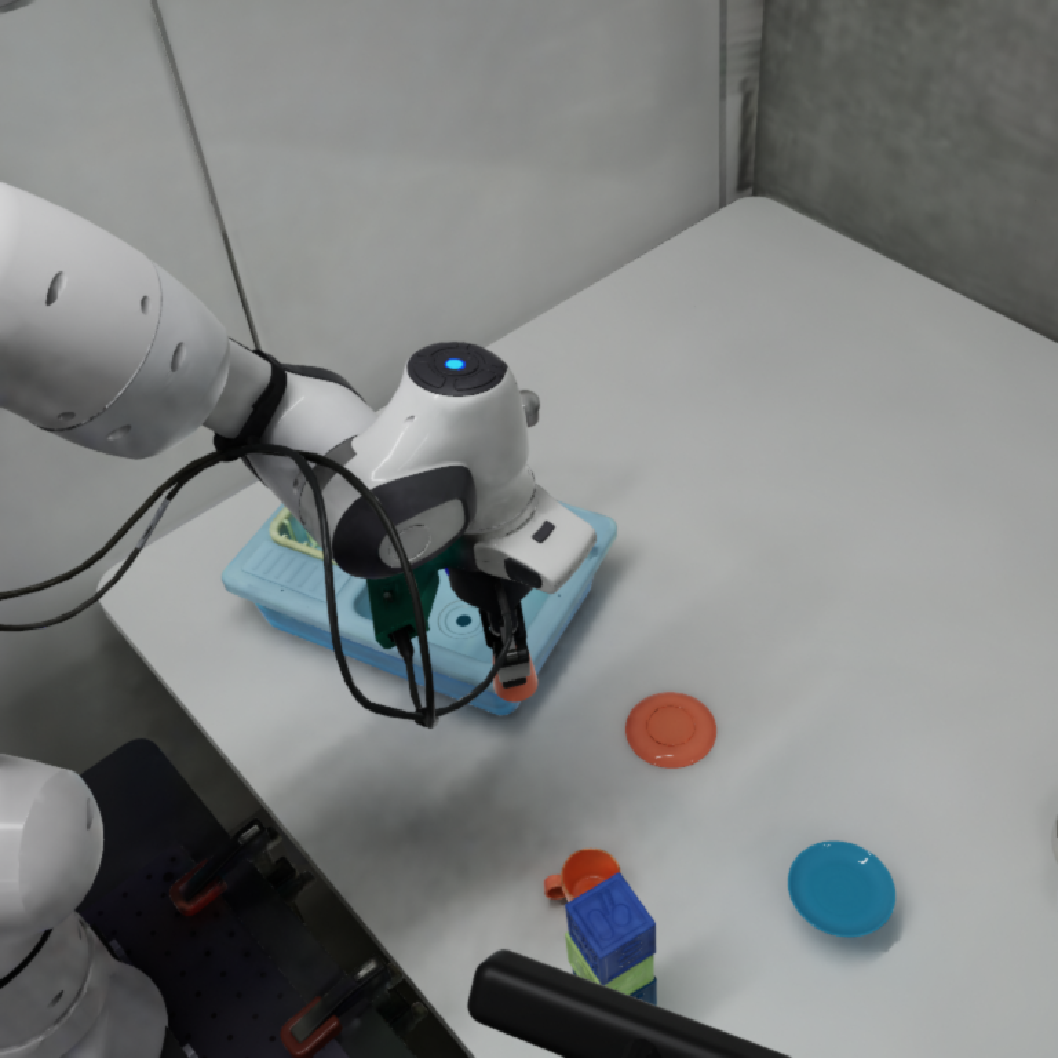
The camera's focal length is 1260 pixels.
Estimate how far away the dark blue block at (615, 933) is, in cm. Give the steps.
Actual span ≈ 7.4 cm
Opposite edges: (588, 890), (635, 965)
Span in the image = √((635 − 588)² + (965 − 890)²) = 89 px
Distance = focal length × actual span / span in the image = 1260 × 7.4 / 89 = 104.8 cm
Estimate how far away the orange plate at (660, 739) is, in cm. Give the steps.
Actual span ≈ 9.7 cm
Opposite edges: (625, 730), (716, 730)
Span in the image = 716 − 625 = 91 px
Distance = focal length × actual span / span in the image = 1260 × 9.7 / 91 = 134.3 cm
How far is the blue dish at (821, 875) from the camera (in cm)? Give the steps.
Actual span ≈ 9.8 cm
Opposite edges: (792, 864), (891, 913)
Span in the image = √((891 − 792)² + (913 − 864)²) = 110 px
Distance = focal length × actual span / span in the image = 1260 × 9.8 / 110 = 112.3 cm
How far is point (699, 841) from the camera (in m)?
1.274
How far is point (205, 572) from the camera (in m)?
1.582
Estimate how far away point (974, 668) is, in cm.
139.0
